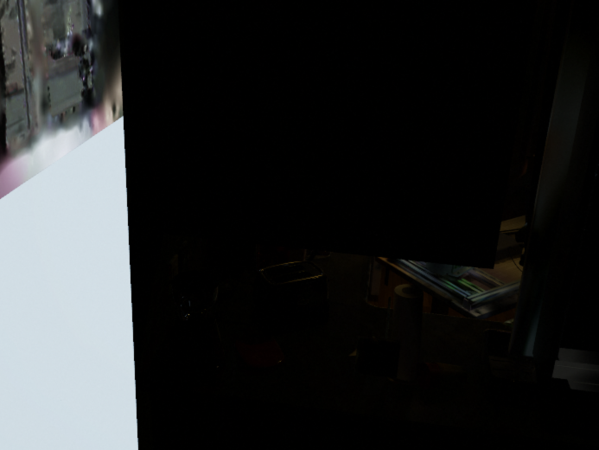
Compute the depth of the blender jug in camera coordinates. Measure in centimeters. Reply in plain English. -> Measured from the camera, the blender jug is 201 cm away.
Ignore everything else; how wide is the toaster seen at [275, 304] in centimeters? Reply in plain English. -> The physical width of the toaster seen at [275, 304] comes out to 26 cm.
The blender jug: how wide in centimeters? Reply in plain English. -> To fit around the blender jug, the fingers should spread 13 cm.
